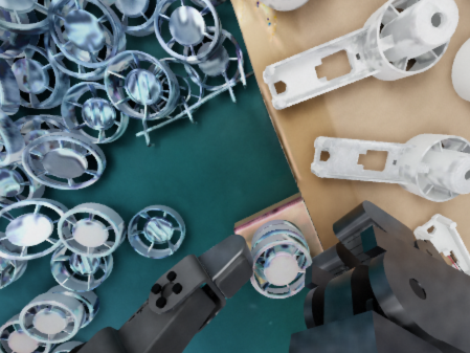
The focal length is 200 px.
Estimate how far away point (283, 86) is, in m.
0.110
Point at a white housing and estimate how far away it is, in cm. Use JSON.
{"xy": [417, 167], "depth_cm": 10.8}
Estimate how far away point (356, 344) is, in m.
0.026
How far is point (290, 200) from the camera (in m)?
0.145
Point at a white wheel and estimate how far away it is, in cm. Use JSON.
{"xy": [280, 269], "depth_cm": 11.8}
